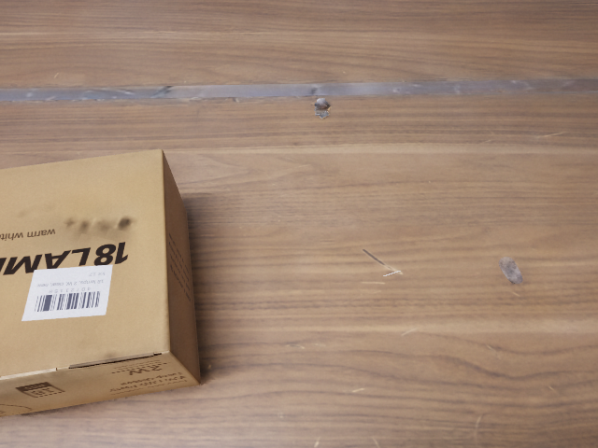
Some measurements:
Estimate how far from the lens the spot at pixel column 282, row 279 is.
394 millimetres
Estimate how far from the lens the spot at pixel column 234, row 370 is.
356 millimetres
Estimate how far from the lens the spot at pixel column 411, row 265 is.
400 millimetres
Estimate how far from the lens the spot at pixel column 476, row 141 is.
469 millimetres
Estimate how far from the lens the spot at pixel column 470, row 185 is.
442 millimetres
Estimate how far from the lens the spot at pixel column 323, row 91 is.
505 millimetres
